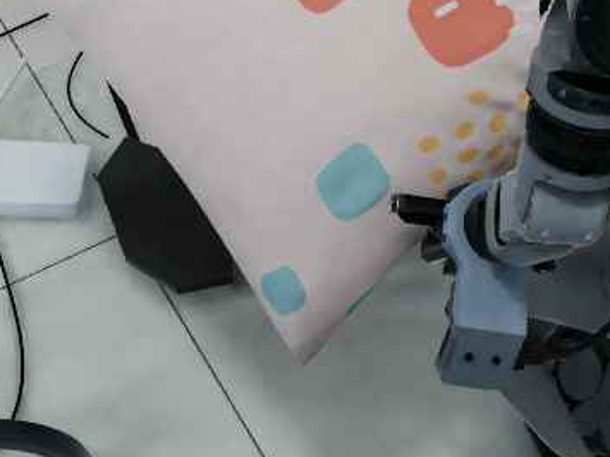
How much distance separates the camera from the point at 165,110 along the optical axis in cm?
90.4

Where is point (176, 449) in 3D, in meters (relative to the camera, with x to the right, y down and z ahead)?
(-0.136, 0.233, 1.291)

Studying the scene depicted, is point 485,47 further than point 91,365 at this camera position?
No

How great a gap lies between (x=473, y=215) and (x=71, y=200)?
758mm

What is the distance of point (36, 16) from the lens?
65.86 inches

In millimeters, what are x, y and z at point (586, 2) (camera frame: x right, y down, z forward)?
(135, -108, 586)

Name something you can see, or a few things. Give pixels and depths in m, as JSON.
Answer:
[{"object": "white router", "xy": [12, 184], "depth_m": 1.465}]

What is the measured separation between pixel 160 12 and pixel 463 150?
241 mm

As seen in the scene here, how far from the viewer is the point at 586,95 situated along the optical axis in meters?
0.624

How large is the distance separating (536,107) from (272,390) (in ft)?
2.405

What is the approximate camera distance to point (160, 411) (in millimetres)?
1317

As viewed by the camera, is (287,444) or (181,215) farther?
(181,215)

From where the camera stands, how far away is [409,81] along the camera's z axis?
86.8 centimetres

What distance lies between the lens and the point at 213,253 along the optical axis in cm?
138.5

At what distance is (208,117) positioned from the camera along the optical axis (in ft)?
2.914

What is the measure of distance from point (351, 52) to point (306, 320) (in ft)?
0.661

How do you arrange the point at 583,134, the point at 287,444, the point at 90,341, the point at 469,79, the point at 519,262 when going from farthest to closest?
the point at 90,341
the point at 287,444
the point at 469,79
the point at 519,262
the point at 583,134

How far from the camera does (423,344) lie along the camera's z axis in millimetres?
1351
